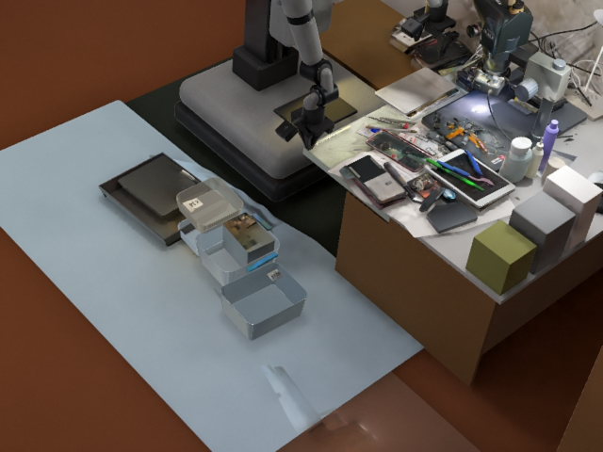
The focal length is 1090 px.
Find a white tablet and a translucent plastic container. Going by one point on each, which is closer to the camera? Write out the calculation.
White tablet: at (472, 195), depth ≈ 268.1 cm
Translucent plastic container: at (201, 209), depth ≈ 302.0 cm
Depths: 268.1 < 302.0
Closer: white tablet
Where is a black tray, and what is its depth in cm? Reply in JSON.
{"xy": [131, 207], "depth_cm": 306.0}
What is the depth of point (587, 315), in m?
2.922
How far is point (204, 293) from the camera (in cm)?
286.1
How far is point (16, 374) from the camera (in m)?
2.630
